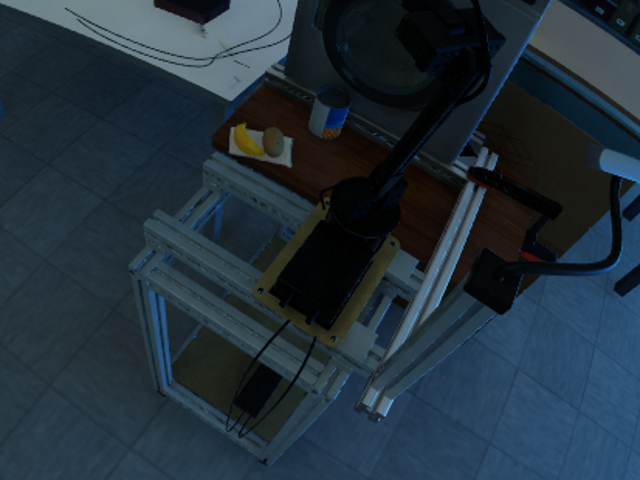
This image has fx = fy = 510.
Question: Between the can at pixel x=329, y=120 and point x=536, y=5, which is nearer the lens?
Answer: point x=536, y=5

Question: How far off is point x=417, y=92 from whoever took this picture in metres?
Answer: 0.855 m

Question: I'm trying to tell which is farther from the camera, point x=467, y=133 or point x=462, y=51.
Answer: point x=467, y=133

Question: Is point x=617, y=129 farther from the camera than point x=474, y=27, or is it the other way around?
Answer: point x=617, y=129

